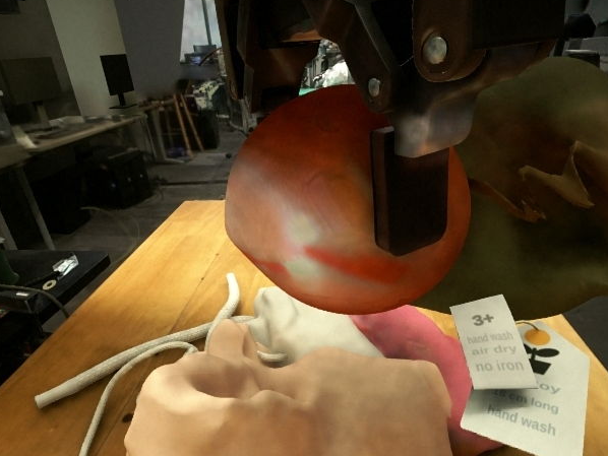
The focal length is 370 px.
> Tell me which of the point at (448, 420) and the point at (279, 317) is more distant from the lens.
The point at (279, 317).
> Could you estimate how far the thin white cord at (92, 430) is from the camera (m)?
0.315 metres.
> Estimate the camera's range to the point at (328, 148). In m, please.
0.110 metres.
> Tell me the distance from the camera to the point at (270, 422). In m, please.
0.180 metres.
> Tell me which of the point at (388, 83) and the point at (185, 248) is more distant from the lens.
The point at (185, 248).
